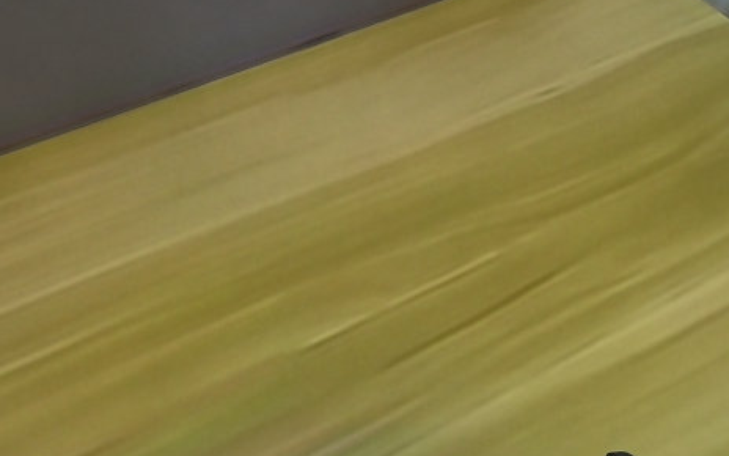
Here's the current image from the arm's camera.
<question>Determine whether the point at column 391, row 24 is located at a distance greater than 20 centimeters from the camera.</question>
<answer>yes</answer>
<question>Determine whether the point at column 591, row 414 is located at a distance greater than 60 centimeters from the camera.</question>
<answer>no</answer>
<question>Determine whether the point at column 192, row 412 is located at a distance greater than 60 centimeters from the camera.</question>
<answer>no</answer>
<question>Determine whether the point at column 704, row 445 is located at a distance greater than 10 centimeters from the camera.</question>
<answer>yes</answer>
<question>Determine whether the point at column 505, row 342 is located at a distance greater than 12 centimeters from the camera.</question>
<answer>yes</answer>
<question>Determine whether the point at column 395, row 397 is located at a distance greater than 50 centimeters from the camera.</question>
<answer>no</answer>
